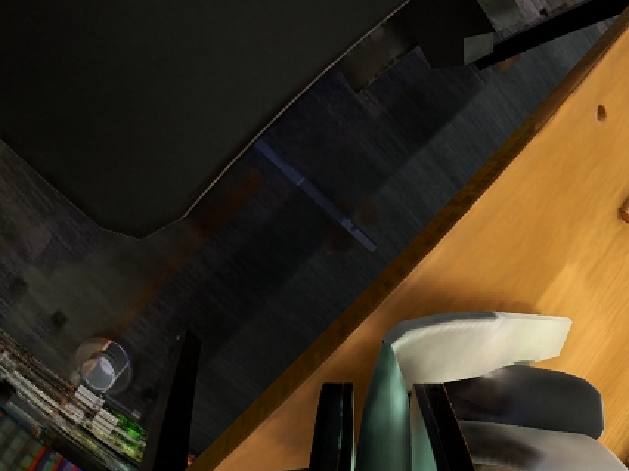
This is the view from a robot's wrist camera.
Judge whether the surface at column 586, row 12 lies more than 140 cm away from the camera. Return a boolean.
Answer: false
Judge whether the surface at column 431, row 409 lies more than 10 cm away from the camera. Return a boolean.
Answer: false
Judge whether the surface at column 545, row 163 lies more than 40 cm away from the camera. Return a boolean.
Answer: false
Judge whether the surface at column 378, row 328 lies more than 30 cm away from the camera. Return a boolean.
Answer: false
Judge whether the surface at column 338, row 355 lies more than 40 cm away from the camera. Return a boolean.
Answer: false
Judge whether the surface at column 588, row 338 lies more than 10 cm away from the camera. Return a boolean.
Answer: true
